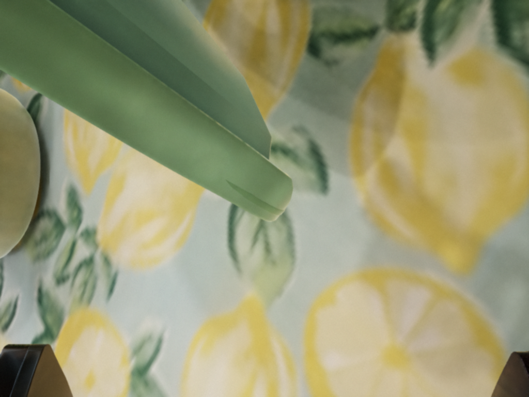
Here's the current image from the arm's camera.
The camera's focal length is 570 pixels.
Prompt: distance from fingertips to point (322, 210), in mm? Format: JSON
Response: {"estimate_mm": 125}

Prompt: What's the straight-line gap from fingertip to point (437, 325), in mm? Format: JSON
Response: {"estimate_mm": 104}

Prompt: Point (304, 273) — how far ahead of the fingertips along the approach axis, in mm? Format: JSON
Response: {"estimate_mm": 90}

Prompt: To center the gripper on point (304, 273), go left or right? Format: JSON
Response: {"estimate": "right"}

